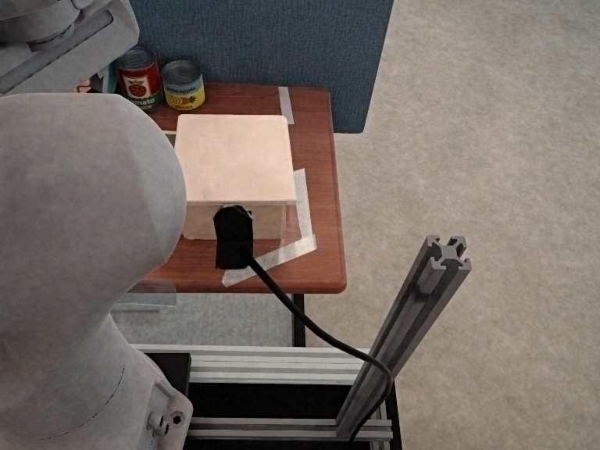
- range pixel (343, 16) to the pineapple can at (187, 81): 26 cm
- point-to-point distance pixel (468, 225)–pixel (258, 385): 113 cm
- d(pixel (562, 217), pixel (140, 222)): 164 cm
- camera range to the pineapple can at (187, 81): 77 cm
